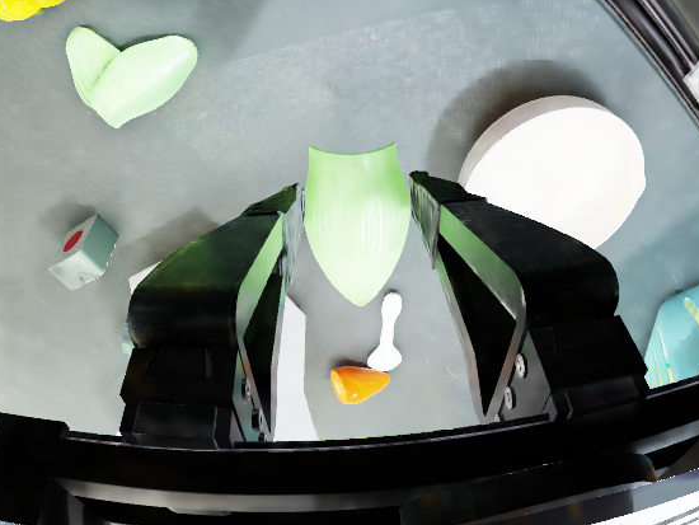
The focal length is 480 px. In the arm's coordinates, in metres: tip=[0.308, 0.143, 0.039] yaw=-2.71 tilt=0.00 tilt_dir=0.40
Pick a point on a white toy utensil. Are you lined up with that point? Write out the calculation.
White toy utensil: pixel (378, 357)
Where the gripper would land: (343, 69)
Offset right in the image ≈ 0.021 m
Offset up in the image ≈ -0.242 m
Image right, in the arm's axes = (cos(yaw), sin(yaw)) = (cos(-2.71), sin(-2.71)) = (-0.908, -0.418)
Image up, in the arm's axes = (-sin(yaw), cos(yaw)) = (0.418, -0.908)
Move = offset right · image right + offset up · image up = 0.021 · (-0.908, -0.418) + (-0.242) · (0.418, -0.908) = (-0.120, 0.211) m
New position = tip + move = (0.308, 0.143) + (-0.120, 0.211) = (0.188, 0.354) m
Length of the move = √((-0.120)² + 0.211²) = 0.243 m
Lined up (within 0.02 m)? 0.243 ≥ 0.02, so no
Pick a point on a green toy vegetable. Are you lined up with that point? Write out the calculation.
Green toy vegetable: pixel (132, 89)
Where the gripper would land: (343, 69)
Offset right in the image ≈ -0.108 m
Offset up in the image ≈ 0.004 m
Image right, in the arm's axes = (cos(yaw), sin(yaw)) = (cos(-2.71), sin(-2.71)) = (-0.908, -0.418)
Image up, in the arm's axes = (-sin(yaw), cos(yaw)) = (0.418, -0.908)
Move = offset right · image right + offset up · image up = -0.108 · (-0.908, -0.418) + 0.004 · (0.418, -0.908) = (0.100, 0.042) m
New position = tip + move = (0.308, 0.143) + (0.100, 0.042) = (0.408, 0.185) m
Length of the move = √(0.100² + 0.042²) = 0.108 m
Lined up (within 0.02 m)? 0.108 ≥ 0.02, so no
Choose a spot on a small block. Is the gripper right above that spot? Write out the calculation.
Small block: pixel (80, 256)
Where the gripper would land: (343, 69)
Offset right in the image ≈ -0.162 m
Offset up in the image ≈ -0.087 m
Image right, in the arm's axes = (cos(yaw), sin(yaw)) = (cos(-2.71), sin(-2.71)) = (-0.908, -0.418)
Image up, in the arm's axes = (-sin(yaw), cos(yaw)) = (0.418, -0.908)
Move = offset right · image right + offset up · image up = -0.162 · (-0.908, -0.418) + (-0.087) · (0.418, -0.908) = (0.111, 0.147) m
New position = tip + move = (0.308, 0.143) + (0.111, 0.147) = (0.419, 0.290) m
Length of the move = √(0.111² + 0.147²) = 0.184 m
Lined up (within 0.02 m)? 0.184 ≥ 0.02, so no
